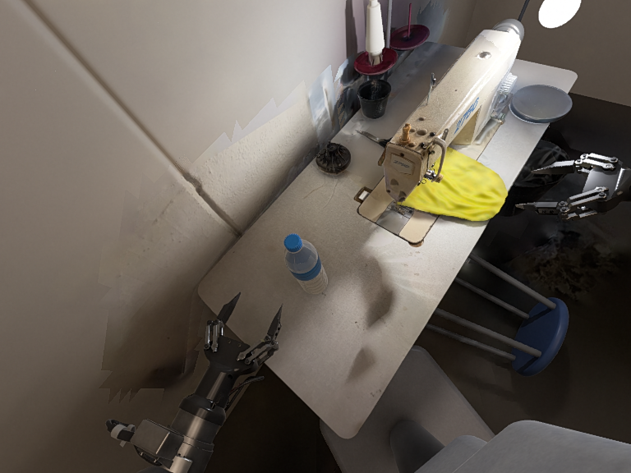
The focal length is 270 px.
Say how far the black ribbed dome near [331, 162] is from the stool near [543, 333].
The black ribbed dome near [331, 162] and the stool near [543, 333] are 38.6 inches apart.
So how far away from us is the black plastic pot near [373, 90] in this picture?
The camera depth at the black plastic pot near [373, 90] is 34.6 inches.
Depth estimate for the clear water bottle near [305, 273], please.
Relative to the camera, the clear water bottle near [305, 273] sits at a depth of 19.9 inches.
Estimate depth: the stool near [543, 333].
The distance between the lens and the stool near [543, 333] is 38.3 inches.
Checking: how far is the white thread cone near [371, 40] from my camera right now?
The white thread cone near [371, 40] lies at roughly 29.6 inches from the camera.
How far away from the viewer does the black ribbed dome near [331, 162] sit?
The black ribbed dome near [331, 162] sits 30.8 inches from the camera.
